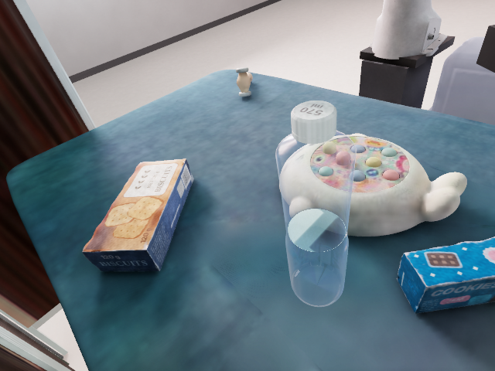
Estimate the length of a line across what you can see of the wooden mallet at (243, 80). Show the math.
Physical size ~ 7.3 cm
Opposite edges: (243, 67), (245, 96)
Size in the image = sqrt((245 - 243)**2 + (96 - 67)**2) = 29 px
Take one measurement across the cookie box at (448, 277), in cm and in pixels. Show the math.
Physical size ~ 6.6 cm
Opposite edges: (444, 246), (453, 307)
Size in the image = sqrt((453 - 444)**2 + (307 - 246)**2) = 62 px
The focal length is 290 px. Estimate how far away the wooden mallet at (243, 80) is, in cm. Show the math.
Depth = focal length * physical size / size in the image = 290 * 7.3 / 29 = 73.0 cm
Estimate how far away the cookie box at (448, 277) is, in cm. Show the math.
Depth = focal length * physical size / size in the image = 290 * 6.6 / 62 = 30.9 cm
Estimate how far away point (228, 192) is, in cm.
51.9
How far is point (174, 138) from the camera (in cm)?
69.7
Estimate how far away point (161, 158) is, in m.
0.641
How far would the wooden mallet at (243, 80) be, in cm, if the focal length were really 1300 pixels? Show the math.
Depth = focal length * physical size / size in the image = 1300 * 7.3 / 29 = 327.2 cm
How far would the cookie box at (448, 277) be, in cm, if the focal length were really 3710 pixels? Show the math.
Depth = focal length * physical size / size in the image = 3710 * 6.6 / 62 = 394.9 cm
